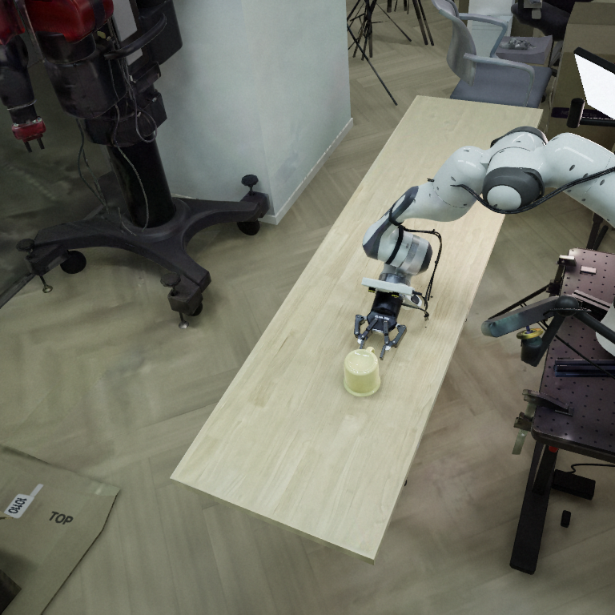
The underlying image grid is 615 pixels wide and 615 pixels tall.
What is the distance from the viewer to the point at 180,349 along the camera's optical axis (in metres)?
2.698

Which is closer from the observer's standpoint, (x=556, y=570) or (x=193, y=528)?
(x=556, y=570)

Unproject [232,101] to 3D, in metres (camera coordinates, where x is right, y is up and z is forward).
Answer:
(-0.337, 0.927, 2.825)

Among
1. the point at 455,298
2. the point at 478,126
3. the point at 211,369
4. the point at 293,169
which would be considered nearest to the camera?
the point at 455,298

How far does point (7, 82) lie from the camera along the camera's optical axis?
208.8 cm

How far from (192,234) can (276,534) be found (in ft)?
4.794

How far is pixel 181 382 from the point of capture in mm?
2571

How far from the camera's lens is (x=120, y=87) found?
2277mm

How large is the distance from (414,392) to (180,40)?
1793mm

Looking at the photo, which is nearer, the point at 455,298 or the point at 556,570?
the point at 455,298

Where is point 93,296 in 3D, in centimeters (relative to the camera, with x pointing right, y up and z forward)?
(-101.8, 5.1, 298.4)

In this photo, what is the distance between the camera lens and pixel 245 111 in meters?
2.834

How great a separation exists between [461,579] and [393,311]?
904 millimetres

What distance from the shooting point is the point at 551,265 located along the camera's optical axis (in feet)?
9.364

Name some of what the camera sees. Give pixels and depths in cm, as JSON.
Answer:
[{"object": "grey chair", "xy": [472, 73], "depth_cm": 303.9}, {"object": "yellow cup", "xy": [355, 379], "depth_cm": 155.2}]

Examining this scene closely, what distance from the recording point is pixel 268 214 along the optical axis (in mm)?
3226

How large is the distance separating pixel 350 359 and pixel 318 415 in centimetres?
15.9

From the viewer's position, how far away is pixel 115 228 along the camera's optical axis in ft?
9.592
